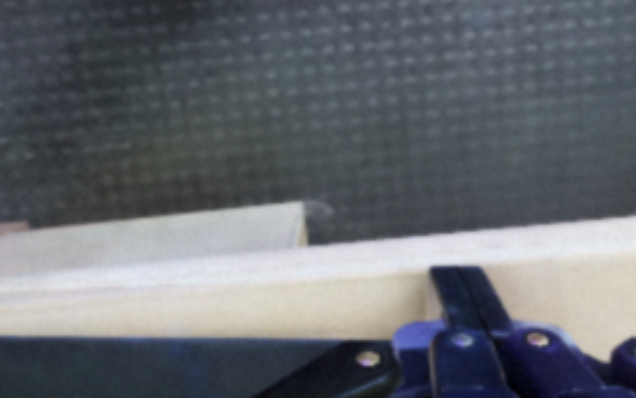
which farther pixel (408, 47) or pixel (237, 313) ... pixel (408, 47)
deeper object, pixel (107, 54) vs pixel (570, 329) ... pixel (107, 54)
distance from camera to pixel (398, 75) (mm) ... 901
